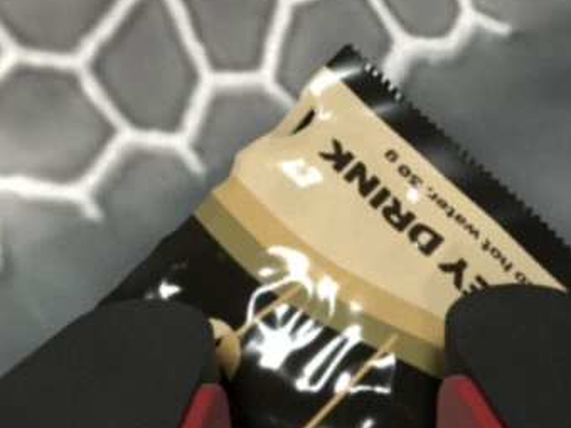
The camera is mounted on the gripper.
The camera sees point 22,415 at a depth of 13.3 cm.
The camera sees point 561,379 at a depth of 13.4 cm.
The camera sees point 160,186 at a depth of 21.1 cm.
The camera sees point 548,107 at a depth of 21.3 cm.
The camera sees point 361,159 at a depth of 20.2 cm.
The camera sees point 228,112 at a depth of 21.4 cm.
